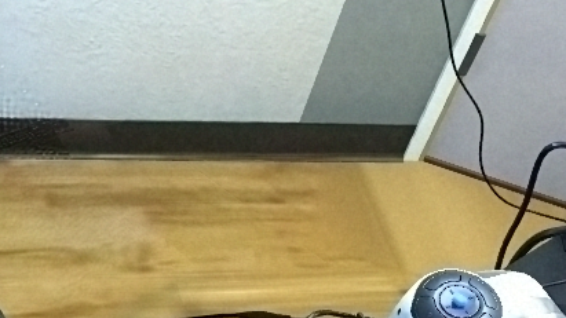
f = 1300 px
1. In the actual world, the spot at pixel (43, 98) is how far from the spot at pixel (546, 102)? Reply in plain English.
Measured point to point, the spot at pixel (43, 98) and the spot at pixel (546, 102) are 1.07 m apart.
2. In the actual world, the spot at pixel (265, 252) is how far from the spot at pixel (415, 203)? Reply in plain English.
Measured point to point, the spot at pixel (265, 252) and the spot at pixel (415, 203) are 0.41 m apart.
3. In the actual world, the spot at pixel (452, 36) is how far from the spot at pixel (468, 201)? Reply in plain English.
Measured point to point, the spot at pixel (452, 36) and the spot at pixel (468, 201) are 0.40 m apart.
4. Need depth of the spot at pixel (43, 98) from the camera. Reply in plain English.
The camera is separated from the spot at pixel (43, 98) by 2.57 m.
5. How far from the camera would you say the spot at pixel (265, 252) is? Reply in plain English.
In camera coordinates, the spot at pixel (265, 252) has a depth of 2.65 m.
